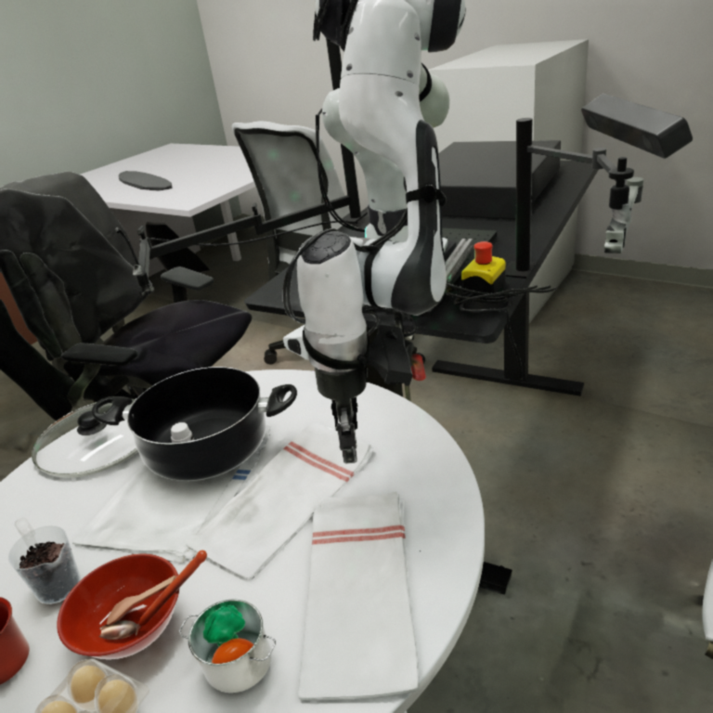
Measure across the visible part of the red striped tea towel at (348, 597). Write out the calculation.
Physical size ~ 14.3 cm
Edge pixels: (307, 600), (410, 593)
Apparent size = sqrt((410 - 307)**2 + (600 - 593)**2) = 103 px
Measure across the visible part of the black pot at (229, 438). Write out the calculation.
Physical size ~ 29.4 cm
Edge pixels: (135, 445), (296, 391)
Apparent size = sqrt((296 - 135)**2 + (445 - 391)**2) = 170 px
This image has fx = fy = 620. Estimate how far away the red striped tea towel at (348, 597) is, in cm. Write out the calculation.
Distance from the camera = focal length * physical size / apparent size = 620 * 14.3 / 103 = 86.1 cm
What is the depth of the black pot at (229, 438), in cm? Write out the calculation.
Distance from the camera = focal length * physical size / apparent size = 620 * 29.4 / 170 = 107.2 cm
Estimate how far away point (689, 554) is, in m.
1.70
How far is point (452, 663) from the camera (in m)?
1.51
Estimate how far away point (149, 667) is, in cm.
81.8
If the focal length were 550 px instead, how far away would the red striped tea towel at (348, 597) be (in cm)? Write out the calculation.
Distance from the camera = focal length * physical size / apparent size = 550 * 14.3 / 103 = 76.4 cm
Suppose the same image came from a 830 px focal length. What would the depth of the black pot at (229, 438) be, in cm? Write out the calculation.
Distance from the camera = focal length * physical size / apparent size = 830 * 29.4 / 170 = 143.5 cm
